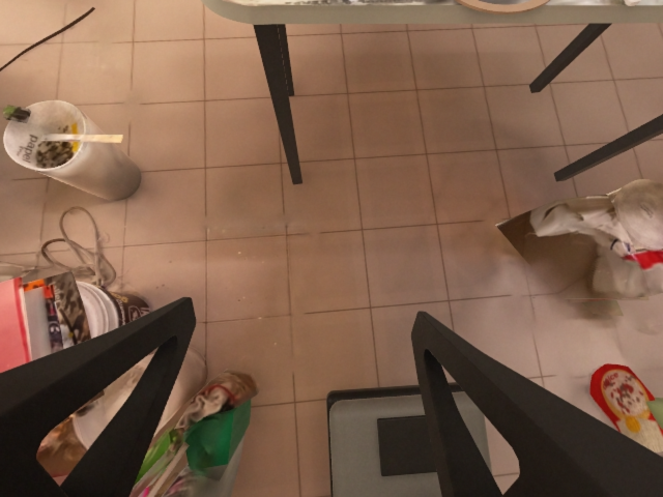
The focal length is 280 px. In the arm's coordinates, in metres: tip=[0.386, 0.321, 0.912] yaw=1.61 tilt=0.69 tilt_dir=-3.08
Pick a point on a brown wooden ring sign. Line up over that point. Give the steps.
Brown wooden ring sign: at (491, 7)
Where the gripper would land: (319, 300)
Gap right in the picture ≈ 0.176 m
Gap up in the picture ≈ 0.338 m
Picture right, in the arm's axes = (cos(yaw), sin(yaw)) = (cos(1.61), sin(1.61)) = (-0.039, 0.999)
Picture up, in the arm's axes = (-sin(yaw), cos(yaw)) = (-0.999, -0.039)
Move = gap right · picture right + gap up · picture up = 0.176 · (-0.039, 0.999) + 0.338 · (-0.999, -0.039) = (-0.345, 0.163) m
Target = tip + move = (0.386, 0.321) + (-0.345, 0.163) = (0.041, 0.484) m
Distance to move = √((-0.345)² + 0.163²) = 0.382 m
Lined up before moving (within 0.02 m)? 0.382 ≥ 0.02, so no
